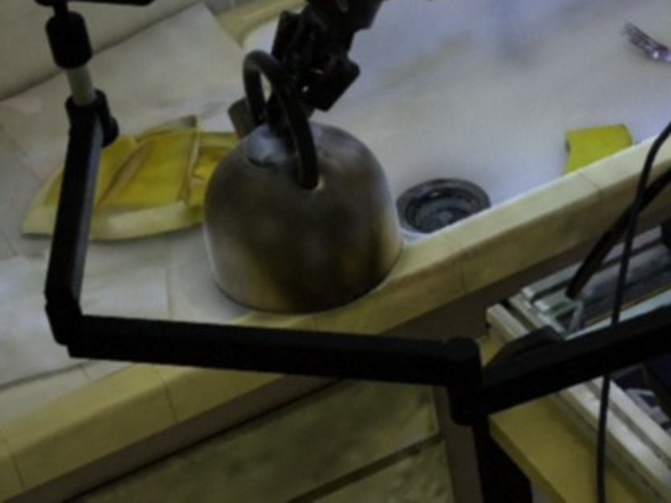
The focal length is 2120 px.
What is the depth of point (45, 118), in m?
2.383
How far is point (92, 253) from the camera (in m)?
2.180
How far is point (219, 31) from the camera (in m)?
2.446
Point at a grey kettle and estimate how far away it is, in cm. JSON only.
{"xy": [259, 257], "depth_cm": 199.9}
